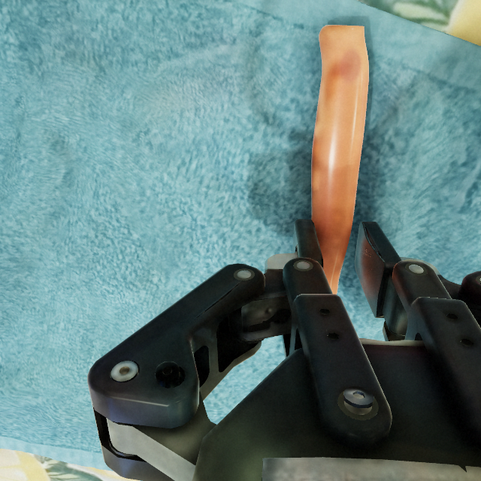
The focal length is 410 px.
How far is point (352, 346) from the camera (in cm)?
8.7
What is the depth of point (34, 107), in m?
0.163
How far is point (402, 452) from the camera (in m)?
0.069
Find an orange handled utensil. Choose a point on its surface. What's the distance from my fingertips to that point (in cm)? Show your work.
Where the fingertips would meet: at (332, 241), depth ≈ 17.2 cm
Orange handled utensil: at (337, 150), depth ≈ 14.7 cm
Forward = object depth - fingertip depth = 14.7 - 17.2 = -2.5 cm
Right of the fingertips ≈ -0.4 cm
Down from the fingertips ≈ -3.3 cm
Distance = √(forward² + right² + down²) = √((-2.5)² + (-0.4)² + (-3.3)²) = 4.2 cm
